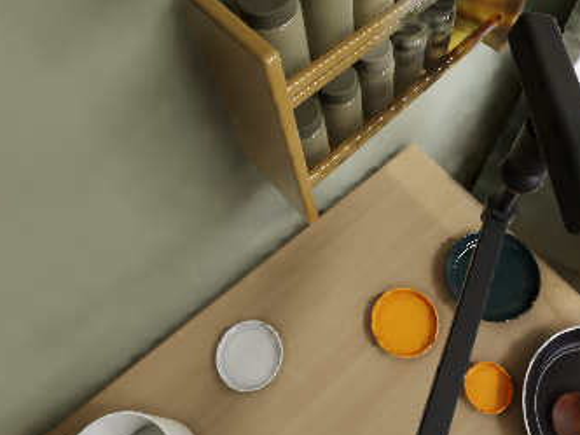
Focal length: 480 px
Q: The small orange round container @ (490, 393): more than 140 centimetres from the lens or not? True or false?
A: False.
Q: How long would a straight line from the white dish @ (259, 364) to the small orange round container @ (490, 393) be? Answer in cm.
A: 29.5 centimetres
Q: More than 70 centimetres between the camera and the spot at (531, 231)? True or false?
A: True.
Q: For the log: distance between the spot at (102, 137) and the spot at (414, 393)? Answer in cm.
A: Close to 47.9 centimetres.
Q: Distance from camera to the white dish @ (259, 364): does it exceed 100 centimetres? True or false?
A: False.
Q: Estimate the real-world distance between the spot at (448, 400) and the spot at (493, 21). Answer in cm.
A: Estimated: 37.1 centimetres.
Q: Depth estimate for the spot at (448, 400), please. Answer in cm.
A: 39.0 centimetres or so.
